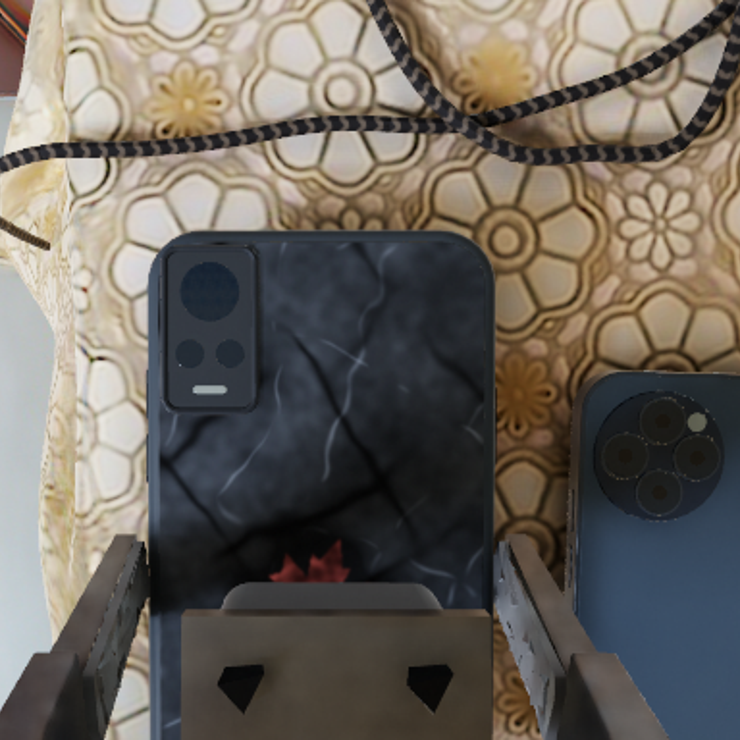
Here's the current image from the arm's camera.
My fingers reach the black braided cable at pixel <606, 153> once I move 6.8 cm to the right, 8.4 cm up and 4.6 cm forward.
